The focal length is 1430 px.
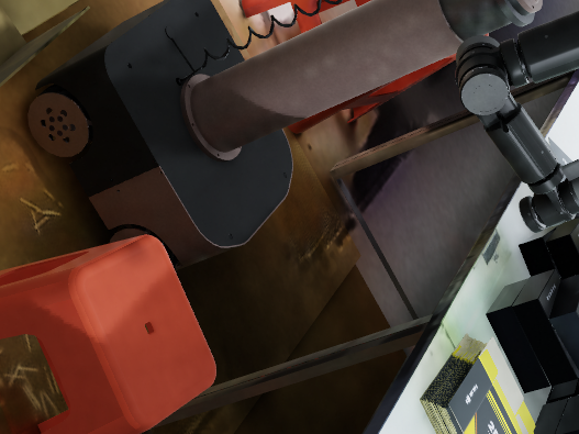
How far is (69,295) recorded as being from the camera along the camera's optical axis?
2133 millimetres

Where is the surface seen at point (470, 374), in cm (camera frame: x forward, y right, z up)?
(236.2, 29.9, -25.9)

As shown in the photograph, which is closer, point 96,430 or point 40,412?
point 96,430

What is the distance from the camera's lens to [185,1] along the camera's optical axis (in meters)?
3.064

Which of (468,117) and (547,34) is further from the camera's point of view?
(468,117)

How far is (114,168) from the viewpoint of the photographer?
2836 millimetres

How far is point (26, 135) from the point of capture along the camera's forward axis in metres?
2.885

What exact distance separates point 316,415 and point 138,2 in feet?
3.502

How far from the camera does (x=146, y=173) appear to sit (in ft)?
9.224

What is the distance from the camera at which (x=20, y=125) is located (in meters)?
2.878

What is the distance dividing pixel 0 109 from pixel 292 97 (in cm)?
58.4

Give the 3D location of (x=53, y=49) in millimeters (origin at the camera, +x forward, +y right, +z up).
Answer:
(3045, -503, 356)

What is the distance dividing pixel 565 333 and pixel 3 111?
1.179 metres

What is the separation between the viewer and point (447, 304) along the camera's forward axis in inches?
98.16

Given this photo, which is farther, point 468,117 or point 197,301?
point 468,117

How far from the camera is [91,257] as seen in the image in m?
2.225

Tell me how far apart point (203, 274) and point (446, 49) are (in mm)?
855

